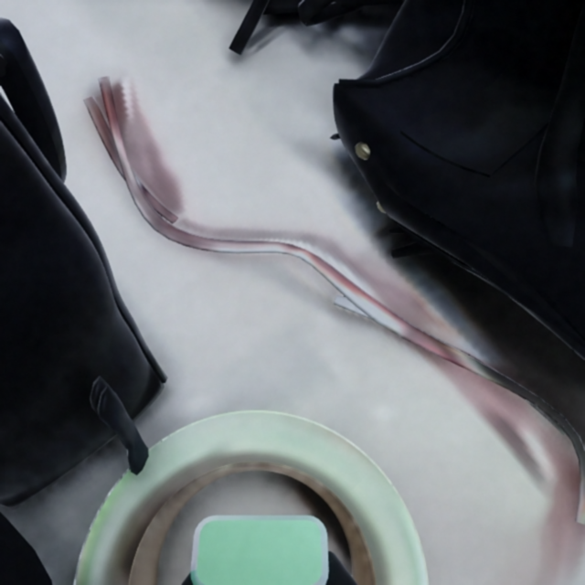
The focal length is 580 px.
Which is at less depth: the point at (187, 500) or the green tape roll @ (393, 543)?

the green tape roll @ (393, 543)

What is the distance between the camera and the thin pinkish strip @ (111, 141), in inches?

11.5 inches

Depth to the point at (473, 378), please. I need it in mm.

262 millimetres

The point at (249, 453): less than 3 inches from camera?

no

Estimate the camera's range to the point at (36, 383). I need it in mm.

140 millimetres

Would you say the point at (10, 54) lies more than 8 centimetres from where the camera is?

yes

